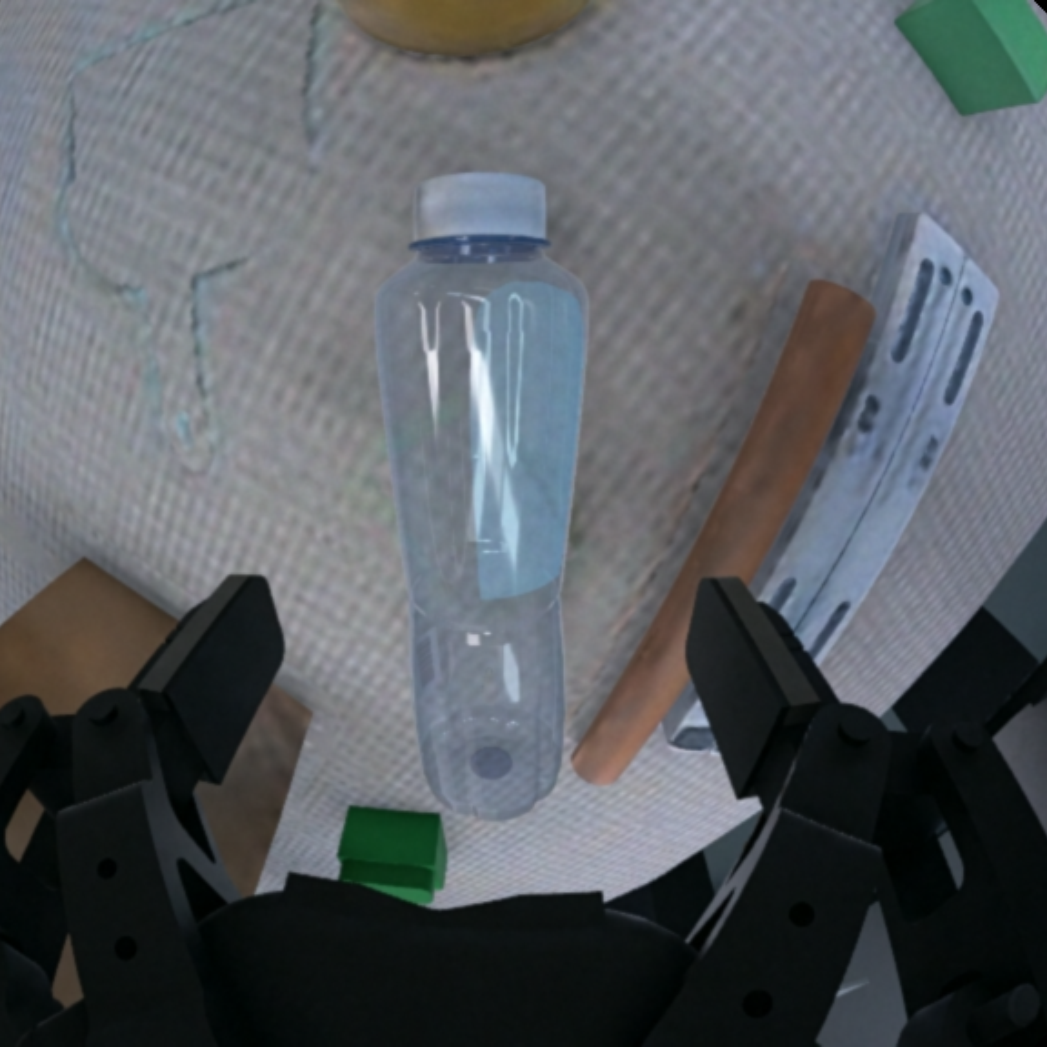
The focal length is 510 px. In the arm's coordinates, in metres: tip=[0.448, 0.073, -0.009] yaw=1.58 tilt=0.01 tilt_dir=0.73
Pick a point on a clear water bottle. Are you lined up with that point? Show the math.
Clear water bottle: pixel (491, 500)
Going straight down, the gripper lands at: (487, 528)
Error right in the picture: about 0.001 m
Error up in the picture: about 0.008 m
Picture right, in the arm's axes = (cos(yaw), sin(yaw)) = (cos(1.58), sin(1.58)) = (-0.009, 1.000)
Picture up, in the arm's axes = (-sin(yaw), cos(yaw)) = (-1.000, -0.009)
Move = error right * picture right + error up * picture up = 0.001 * (-0.009, 1.000) + 0.008 * (-1.000, -0.009) = (-0.008, 0.001) m
Target = tip + move = (0.448, 0.073) + (-0.008, 0.001) = (0.440, 0.074) m
Length of the move = sqrt((-0.008)^2 + 0.001^2) = 0.008 m
Lined up (within 0.02 m)? 0.008 < 0.02, so yes
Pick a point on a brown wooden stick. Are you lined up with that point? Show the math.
Brown wooden stick: pixel (831, 328)
Going straight down, the gripper lands at: (487, 528)
Error right in the picture: about 0.113 m
Error up in the picture: about 0.057 m
Picture right, in the arm's axes = (cos(yaw), sin(yaw)) = (cos(1.58), sin(1.58)) = (-0.009, 1.000)
Picture up, in the arm's axes = (-sin(yaw), cos(yaw)) = (-1.000, -0.009)
Move = error right * picture right + error up * picture up = 0.113 * (-0.009, 1.000) + 0.057 * (-1.000, -0.009) = (-0.058, 0.112) m
Target = tip + move = (0.448, 0.073) + (-0.058, 0.112) = (0.390, 0.185) m
Length of the move = sqrt((-0.058)^2 + 0.112^2) = 0.126 m
Lined up (within 0.02 m)? 0.126 >= 0.02, so no
